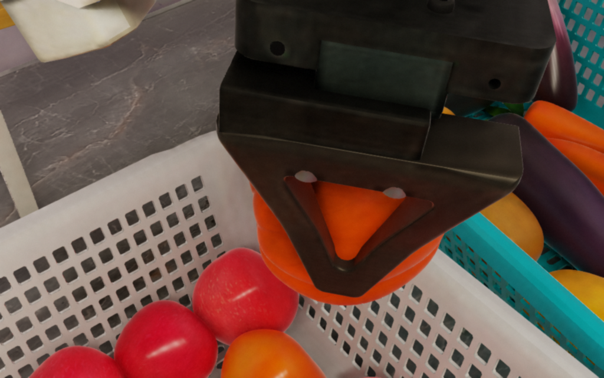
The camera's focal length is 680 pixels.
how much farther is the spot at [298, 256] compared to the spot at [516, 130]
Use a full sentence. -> With the spot at [516, 130] set to zero depth, the spot at [298, 256] sits at 4.0 cm.
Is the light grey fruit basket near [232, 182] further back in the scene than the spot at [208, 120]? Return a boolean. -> False
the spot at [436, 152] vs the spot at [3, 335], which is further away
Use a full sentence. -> Of the spot at [436, 152] and the spot at [3, 335], the camera is farther from the spot at [3, 335].
